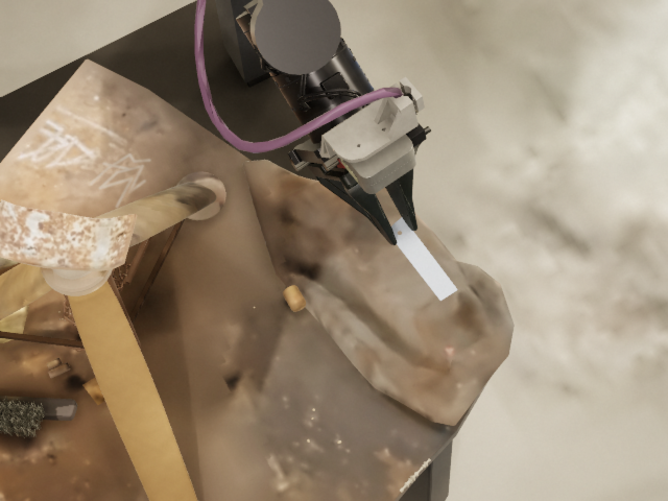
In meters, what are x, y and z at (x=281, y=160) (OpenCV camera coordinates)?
(-0.056, -0.097, 1.968)

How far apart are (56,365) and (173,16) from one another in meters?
0.71

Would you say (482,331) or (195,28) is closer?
(195,28)

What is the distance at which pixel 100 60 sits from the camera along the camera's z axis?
2.02 metres

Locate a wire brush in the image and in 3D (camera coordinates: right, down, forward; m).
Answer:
(25, 411), at (-0.233, 0.122, 1.391)

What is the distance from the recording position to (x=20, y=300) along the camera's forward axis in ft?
4.18

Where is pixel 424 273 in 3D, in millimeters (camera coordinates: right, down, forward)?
(67, 17, 1361)

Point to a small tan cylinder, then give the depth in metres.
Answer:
(292, 293), 1.417 metres

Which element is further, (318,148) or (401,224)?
(401,224)

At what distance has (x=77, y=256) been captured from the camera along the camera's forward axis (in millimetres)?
1182

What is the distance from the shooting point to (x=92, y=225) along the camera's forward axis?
46.79 inches

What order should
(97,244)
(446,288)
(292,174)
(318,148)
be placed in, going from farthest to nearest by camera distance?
(292,174) > (446,288) > (318,148) > (97,244)

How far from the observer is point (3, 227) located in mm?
1182

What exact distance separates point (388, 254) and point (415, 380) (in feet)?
0.34

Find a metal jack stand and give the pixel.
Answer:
(94, 295)

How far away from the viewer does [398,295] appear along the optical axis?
141.3 centimetres

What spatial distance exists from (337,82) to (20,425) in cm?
36.2

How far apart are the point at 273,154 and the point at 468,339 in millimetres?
620

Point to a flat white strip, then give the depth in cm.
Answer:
(405, 244), 137.0 cm

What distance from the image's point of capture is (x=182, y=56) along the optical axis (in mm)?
2018

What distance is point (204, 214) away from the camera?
4.776 ft
